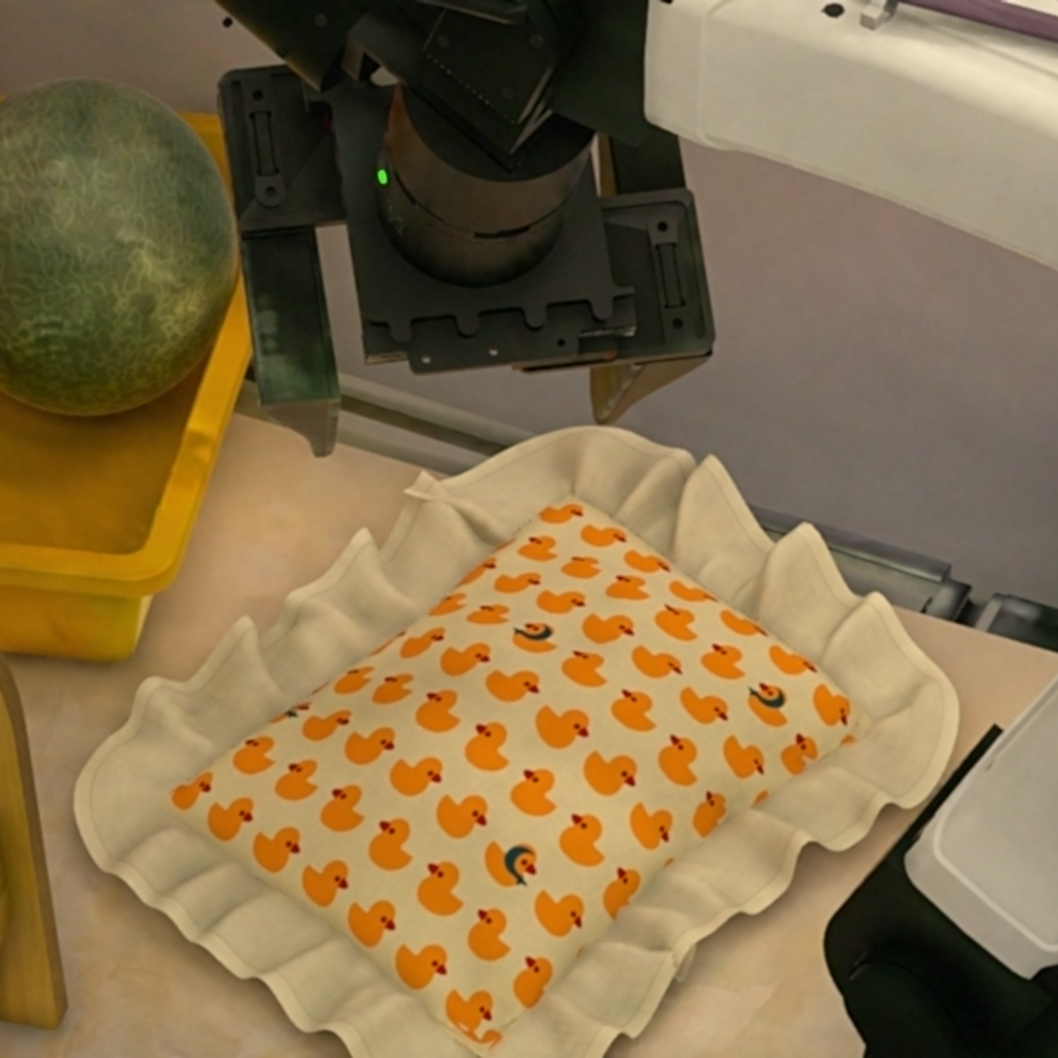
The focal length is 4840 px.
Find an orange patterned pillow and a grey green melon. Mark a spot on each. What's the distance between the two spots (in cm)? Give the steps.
Orange patterned pillow: at (553, 716), depth ≈ 160.2 cm
Grey green melon: at (77, 281), depth ≈ 171.0 cm
Difference across the image ≈ 22.6 cm
Depth difference = 171.0 − 160.2 = 10.8 cm
Straight-line distance = √(difference across the image² + depth difference²) = √(22.6² + 10.8²) = 25.0 cm
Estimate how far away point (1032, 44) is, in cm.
121.0
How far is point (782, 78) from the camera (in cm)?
123.3
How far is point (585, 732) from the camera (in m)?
1.601
